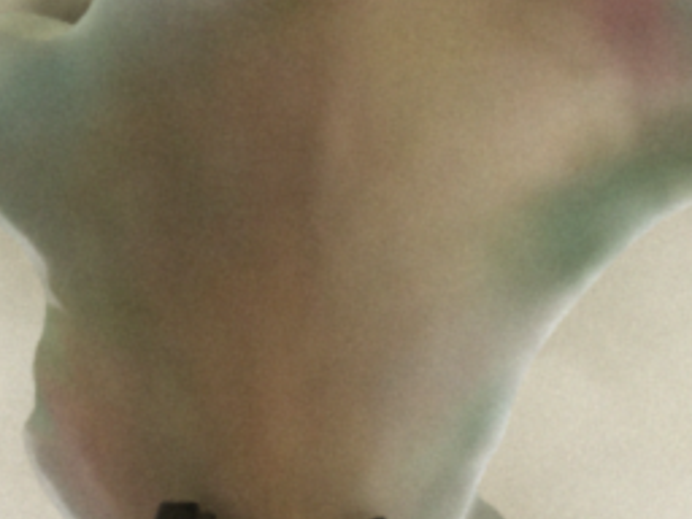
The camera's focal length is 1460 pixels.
- camera to pixel (195, 141) distance pls
Tell me briefly.
- Maybe 159 millimetres.
- Pixel (606, 101) is how far from the camera? Tell me briefly.
- Roughly 157 millimetres from the viewpoint.
- How far is pixel (266, 385) from me, looking through this camera? Tell me briefly.
- Depth: 157 millimetres.
- From this vantage point, how far off is pixel (404, 128)? Answer in a sentence.
- It's 156 millimetres away.
- From the camera, how far is pixel (312, 379)? Tell me briefly.
- 157 millimetres or so.
